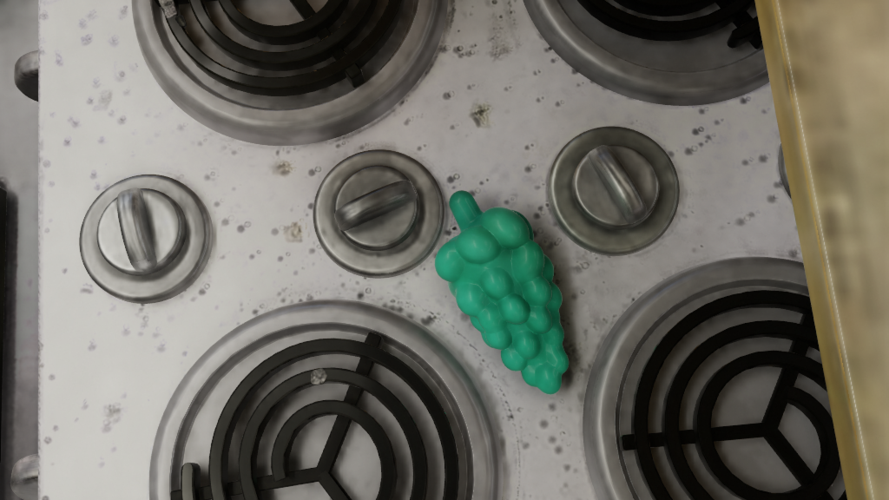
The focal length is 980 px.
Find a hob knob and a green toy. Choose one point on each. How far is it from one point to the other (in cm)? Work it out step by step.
Hob knob: pixel (382, 205), depth ≈ 38.1 cm
Green toy: pixel (495, 259), depth ≈ 36.1 cm
Difference in the image plane ≈ 4.8 cm
Depth difference = 38.1 − 36.1 = 2.0 cm
Distance = √(difference in the image plane² + depth difference²) = √(4.8² + 2.0²) = 5.2 cm
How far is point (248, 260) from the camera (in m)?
0.399
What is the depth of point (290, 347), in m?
0.372
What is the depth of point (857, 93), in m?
0.148
